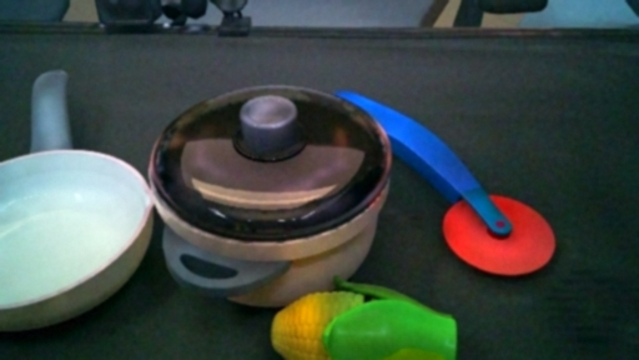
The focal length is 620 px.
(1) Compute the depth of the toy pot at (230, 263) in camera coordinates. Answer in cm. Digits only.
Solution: 26.3
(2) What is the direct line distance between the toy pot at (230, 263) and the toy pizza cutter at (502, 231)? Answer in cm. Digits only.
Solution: 14.9
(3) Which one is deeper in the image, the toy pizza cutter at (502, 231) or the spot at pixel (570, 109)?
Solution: spot at pixel (570, 109)
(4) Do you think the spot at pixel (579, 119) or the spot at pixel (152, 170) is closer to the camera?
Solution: spot at pixel (152, 170)
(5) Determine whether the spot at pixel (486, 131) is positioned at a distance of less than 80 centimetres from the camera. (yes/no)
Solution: Yes.
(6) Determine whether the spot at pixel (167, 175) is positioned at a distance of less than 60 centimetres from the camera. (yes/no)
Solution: Yes.
